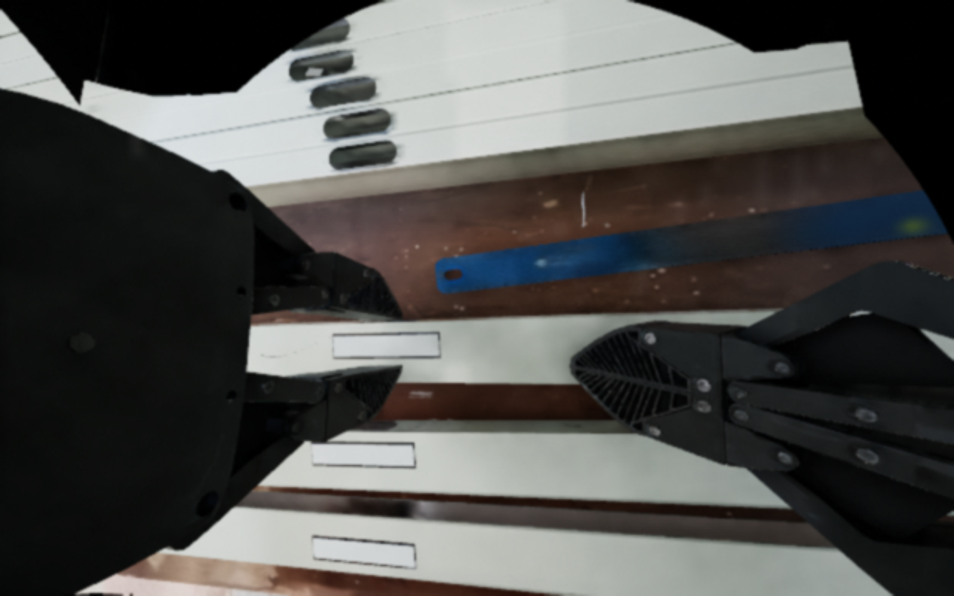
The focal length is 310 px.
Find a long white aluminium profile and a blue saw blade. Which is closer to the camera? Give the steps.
Long white aluminium profile: at (190, 119), depth ≈ 20.2 cm
Blue saw blade: at (907, 222), depth ≈ 16.6 cm
Compare the depths: 16.6 < 20.2
Closer to the camera: blue saw blade
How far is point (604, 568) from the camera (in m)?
0.181
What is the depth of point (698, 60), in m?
0.149
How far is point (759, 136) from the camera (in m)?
0.161
